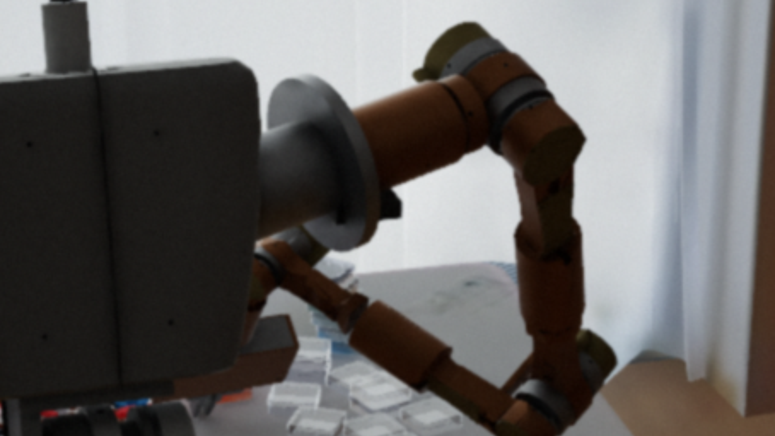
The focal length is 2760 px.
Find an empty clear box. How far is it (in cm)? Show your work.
Position in the image: (287, 394)
Endpoints: (268, 398), (318, 398)
Apparent size = 318 - 268 = 50 px
Physical size ~ 5.8 cm
Distance from the camera = focal length * physical size / apparent size = 2760 * 5.8 / 50 = 320.2 cm
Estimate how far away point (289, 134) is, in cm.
246.9
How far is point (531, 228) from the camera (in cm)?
265.6
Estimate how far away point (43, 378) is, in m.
2.337
